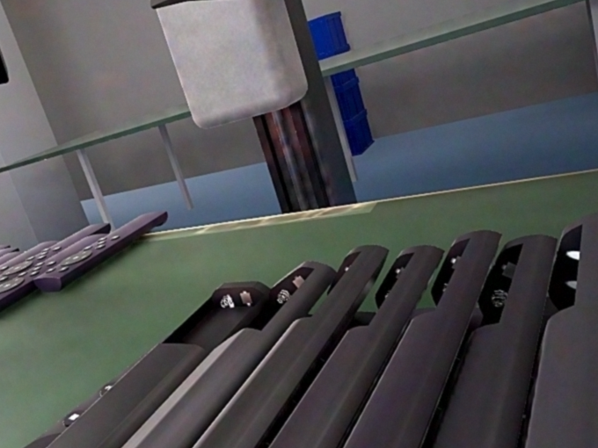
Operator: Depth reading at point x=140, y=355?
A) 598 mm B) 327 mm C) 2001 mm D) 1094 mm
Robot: B)
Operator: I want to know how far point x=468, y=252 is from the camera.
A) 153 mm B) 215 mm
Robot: B)
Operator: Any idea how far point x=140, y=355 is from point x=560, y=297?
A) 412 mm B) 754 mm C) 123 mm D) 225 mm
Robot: D)
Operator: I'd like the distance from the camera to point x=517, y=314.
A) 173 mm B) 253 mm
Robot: A)
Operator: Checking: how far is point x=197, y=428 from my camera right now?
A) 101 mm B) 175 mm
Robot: B)
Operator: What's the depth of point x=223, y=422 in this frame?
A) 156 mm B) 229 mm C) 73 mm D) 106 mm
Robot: A)
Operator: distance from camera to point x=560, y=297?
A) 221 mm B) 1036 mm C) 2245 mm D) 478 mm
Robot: A)
